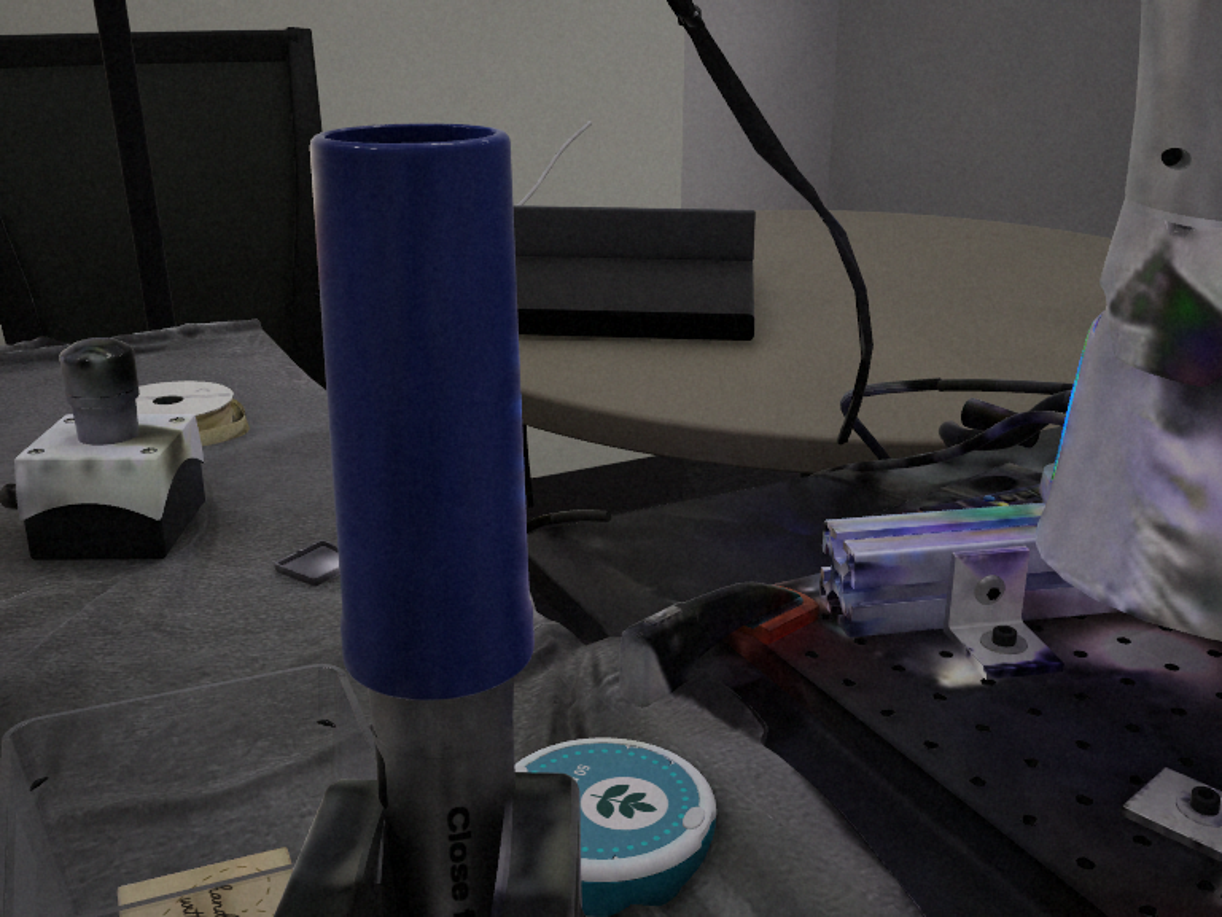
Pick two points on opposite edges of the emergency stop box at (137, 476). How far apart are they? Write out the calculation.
True size ≈ 9.1 cm
Edge pixels: (41, 434), (201, 504)
Size in the image = √((201 - 41)² + (504 - 434)²) = 175 px
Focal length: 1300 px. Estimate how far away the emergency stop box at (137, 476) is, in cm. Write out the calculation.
Depth = focal length × true size / size in the image = 1300 × 9.1 / 175 = 67.6 cm
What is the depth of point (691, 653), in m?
0.527
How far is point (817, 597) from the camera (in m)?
0.598
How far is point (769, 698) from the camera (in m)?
0.543
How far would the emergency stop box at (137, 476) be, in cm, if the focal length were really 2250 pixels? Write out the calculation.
Depth = focal length × true size / size in the image = 2250 × 9.1 / 175 = 117.0 cm
